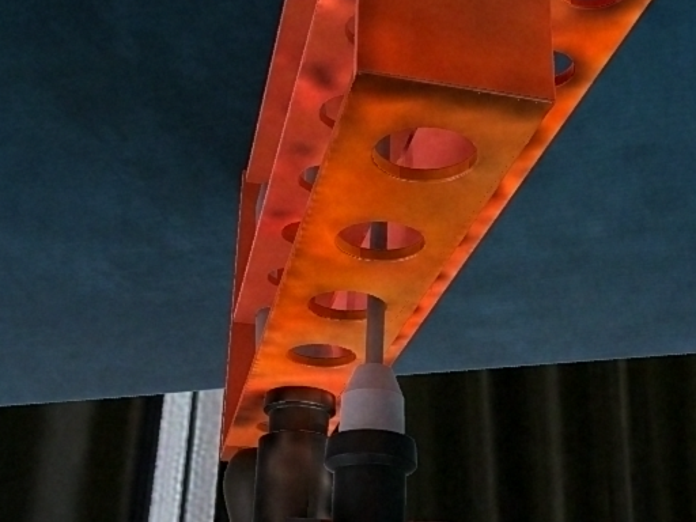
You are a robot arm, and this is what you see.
more distant of the spot at pixel (231, 468) / the spot at pixel (572, 75) ... spot at pixel (231, 468)
more distant of the spot at pixel (613, 38) / the spot at pixel (393, 0) ... spot at pixel (613, 38)
more distant of the spot at pixel (331, 264) / the spot at pixel (273, 439) ... spot at pixel (273, 439)
3D distance between the spot at pixel (331, 264) and the spot at pixel (572, 75) (metres) ... 0.048
